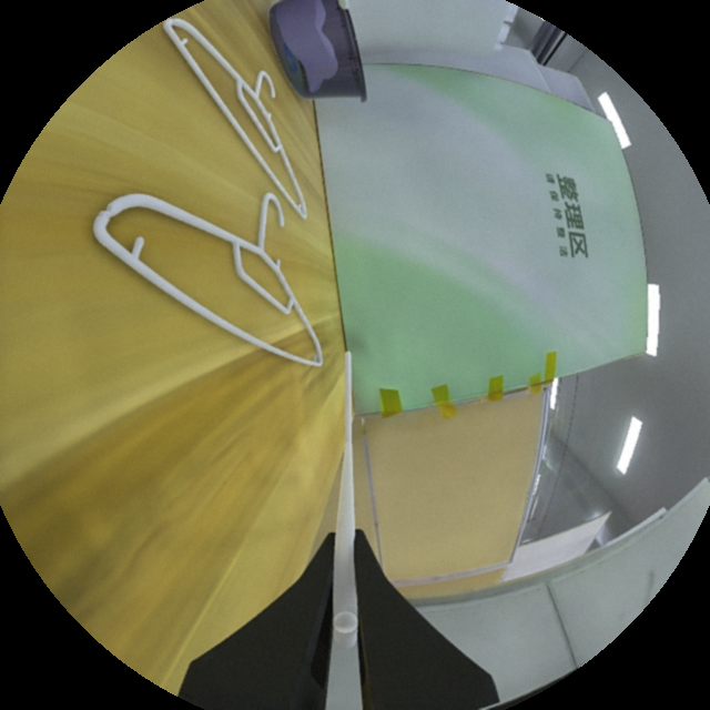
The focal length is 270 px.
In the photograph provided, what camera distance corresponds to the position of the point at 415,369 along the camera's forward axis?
0.722m

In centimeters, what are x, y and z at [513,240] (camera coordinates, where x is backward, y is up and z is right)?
(-64.3, 34.2, 47.1)

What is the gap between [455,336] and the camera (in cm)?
70.5

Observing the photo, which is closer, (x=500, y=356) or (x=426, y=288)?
(x=426, y=288)

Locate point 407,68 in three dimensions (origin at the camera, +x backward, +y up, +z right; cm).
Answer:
(-49.1, 94.5, 17.4)

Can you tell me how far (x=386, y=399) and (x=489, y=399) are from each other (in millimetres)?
331

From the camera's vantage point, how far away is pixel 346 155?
1.925ft

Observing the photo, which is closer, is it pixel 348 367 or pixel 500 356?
pixel 348 367

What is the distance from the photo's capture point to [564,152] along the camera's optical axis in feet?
1.794

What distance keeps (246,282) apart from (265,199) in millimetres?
121

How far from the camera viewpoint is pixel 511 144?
1.837ft

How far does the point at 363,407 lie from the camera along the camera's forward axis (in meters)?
0.739

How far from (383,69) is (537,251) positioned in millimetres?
783

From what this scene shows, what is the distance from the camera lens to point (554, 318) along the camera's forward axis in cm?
69.5

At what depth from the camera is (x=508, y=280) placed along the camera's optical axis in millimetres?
671

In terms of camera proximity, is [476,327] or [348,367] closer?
[348,367]

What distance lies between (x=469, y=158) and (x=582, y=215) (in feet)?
1.592

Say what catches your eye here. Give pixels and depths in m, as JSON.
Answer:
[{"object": "white plastic clothes hanger", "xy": [142, 201], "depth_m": 0.098}, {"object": "dark translucent plastic basin", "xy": [320, 68], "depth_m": 0.285}]
